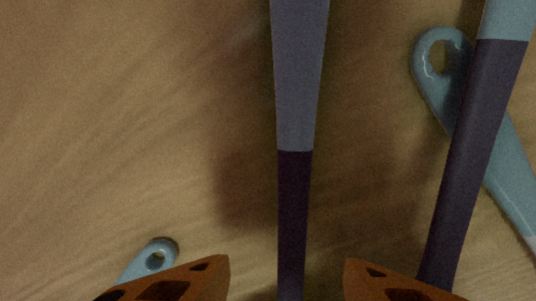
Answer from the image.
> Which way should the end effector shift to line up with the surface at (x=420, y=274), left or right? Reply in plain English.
I'm going with right.
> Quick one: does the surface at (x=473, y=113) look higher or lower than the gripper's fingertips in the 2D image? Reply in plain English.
The surface at (x=473, y=113) is higher in the 2D image.
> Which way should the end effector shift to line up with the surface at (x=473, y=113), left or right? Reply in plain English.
I'm going with right.
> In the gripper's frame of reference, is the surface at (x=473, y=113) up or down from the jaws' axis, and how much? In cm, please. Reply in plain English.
Move 5.4 cm up.
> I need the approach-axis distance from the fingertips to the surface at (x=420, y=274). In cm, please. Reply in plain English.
Around 0.8 cm forward.
